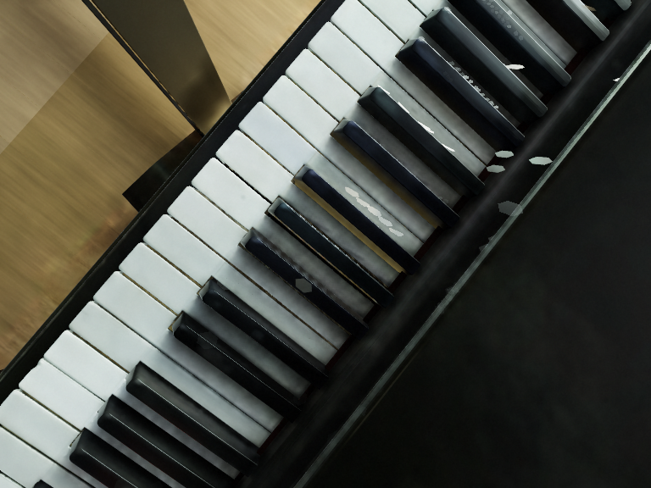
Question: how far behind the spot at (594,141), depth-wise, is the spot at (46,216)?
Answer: About 0.770 meters

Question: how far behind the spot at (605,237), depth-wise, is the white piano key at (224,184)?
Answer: About 0.079 meters

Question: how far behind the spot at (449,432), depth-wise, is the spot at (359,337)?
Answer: About 0.083 meters

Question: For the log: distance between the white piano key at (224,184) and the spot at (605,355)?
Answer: About 0.201 meters

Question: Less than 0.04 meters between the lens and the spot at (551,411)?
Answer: No

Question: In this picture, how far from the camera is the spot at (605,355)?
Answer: About 0.101 meters

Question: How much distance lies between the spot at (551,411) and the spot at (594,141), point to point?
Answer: About 0.116 meters

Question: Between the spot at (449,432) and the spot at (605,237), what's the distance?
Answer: About 0.096 meters

